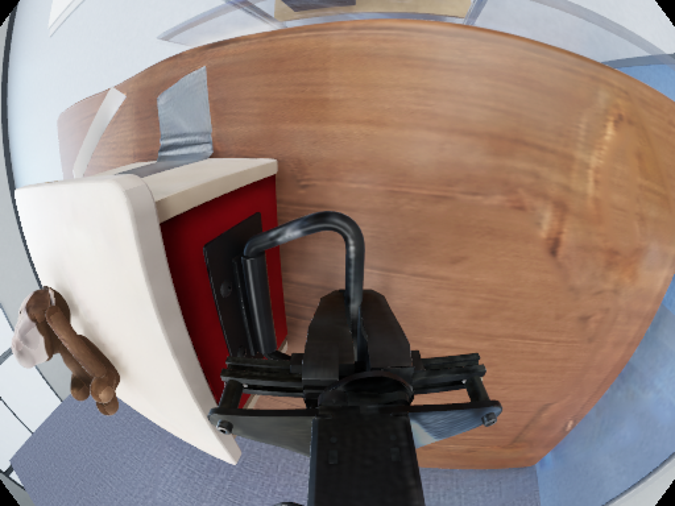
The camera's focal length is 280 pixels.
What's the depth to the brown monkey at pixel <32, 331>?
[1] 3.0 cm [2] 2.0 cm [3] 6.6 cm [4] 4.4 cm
3
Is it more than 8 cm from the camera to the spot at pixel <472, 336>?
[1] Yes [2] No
1
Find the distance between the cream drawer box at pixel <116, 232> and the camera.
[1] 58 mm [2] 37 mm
1
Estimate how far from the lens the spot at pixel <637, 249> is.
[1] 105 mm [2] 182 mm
1
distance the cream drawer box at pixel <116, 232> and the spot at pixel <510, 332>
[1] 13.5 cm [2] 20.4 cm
2
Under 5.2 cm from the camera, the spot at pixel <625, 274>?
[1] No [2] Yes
1
